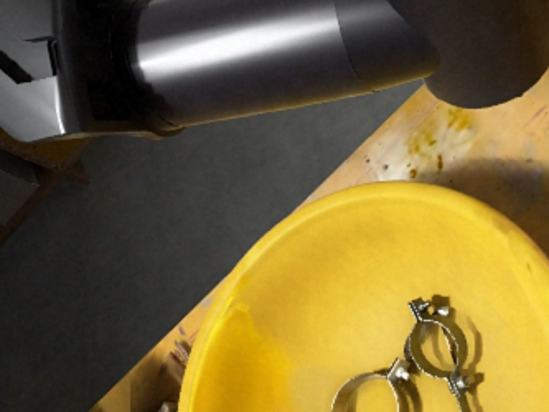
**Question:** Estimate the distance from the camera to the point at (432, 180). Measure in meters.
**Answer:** 0.72 m

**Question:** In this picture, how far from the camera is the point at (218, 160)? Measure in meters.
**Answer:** 2.33 m

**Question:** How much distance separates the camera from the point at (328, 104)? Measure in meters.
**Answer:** 2.12 m

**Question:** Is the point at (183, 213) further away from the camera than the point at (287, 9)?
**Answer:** Yes

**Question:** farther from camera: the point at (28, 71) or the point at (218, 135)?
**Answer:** The point at (218, 135)

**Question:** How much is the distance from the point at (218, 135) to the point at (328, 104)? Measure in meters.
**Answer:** 0.43 m

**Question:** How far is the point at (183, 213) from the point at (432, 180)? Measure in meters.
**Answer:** 1.69 m

